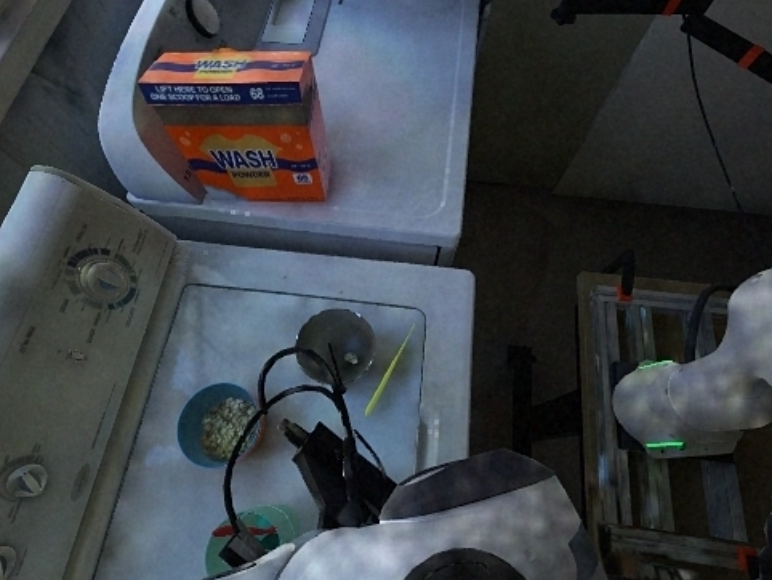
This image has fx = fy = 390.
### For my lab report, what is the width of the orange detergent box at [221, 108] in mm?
249

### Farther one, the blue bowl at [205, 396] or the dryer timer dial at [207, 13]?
dryer timer dial

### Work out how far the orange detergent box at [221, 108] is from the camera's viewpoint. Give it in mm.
564

